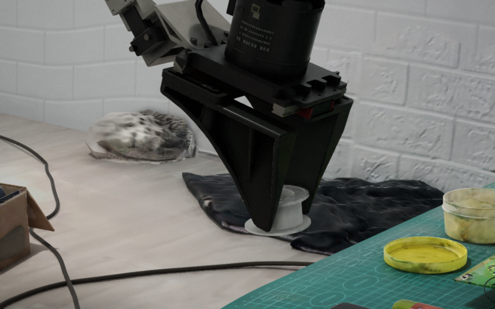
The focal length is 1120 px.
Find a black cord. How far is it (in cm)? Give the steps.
Location: (262, 264)
Opposite edges: (71, 279), (307, 261)
Span in the image = √((307 - 71)² + (279 - 261)²) = 237 px
Actual span ≈ 33.2 cm
Depth = focal length × actual span / span in the image = 1120 × 33.2 / 237 = 156.9 cm
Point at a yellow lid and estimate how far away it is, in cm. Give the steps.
Location: (416, 261)
Opposite edges: (384, 254), (467, 254)
Span in the image = 467 - 384 = 83 px
Actual span ≈ 7.0 cm
Depth = focal length × actual span / span in the image = 1120 × 7.0 / 83 = 94.5 cm
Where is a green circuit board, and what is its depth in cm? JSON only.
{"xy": [479, 272], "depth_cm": 86.9}
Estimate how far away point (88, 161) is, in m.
2.16
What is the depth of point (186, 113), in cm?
74.7
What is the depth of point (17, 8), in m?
2.50
